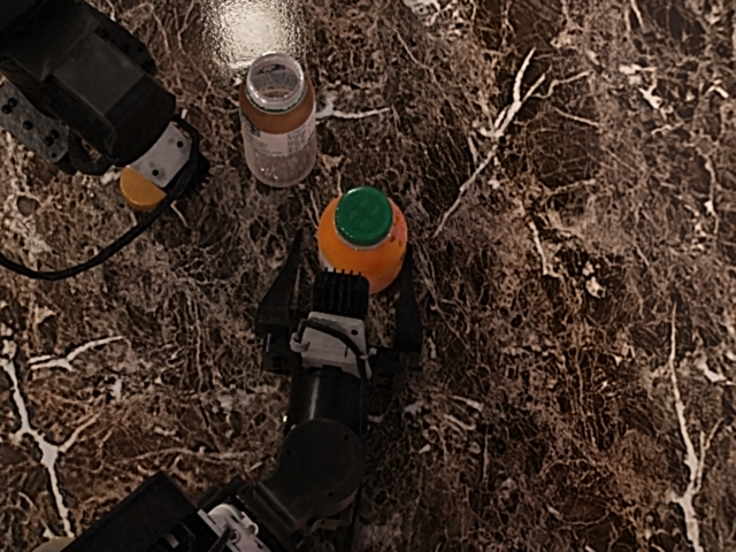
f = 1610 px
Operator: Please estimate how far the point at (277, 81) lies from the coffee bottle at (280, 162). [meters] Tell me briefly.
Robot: 0.059m or so.
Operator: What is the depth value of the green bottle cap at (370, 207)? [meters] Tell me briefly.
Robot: Estimated at 1.096m.
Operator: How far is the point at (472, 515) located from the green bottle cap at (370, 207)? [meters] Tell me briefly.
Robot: Best guess: 0.242m.
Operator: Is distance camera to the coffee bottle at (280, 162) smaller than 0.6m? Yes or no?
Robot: no
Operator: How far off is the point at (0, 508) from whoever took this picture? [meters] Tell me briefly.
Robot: Close to 1.156m.
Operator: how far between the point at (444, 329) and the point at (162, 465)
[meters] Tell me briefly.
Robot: Looks like 0.230m.
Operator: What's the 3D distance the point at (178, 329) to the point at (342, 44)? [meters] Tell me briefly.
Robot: Close to 0.257m.
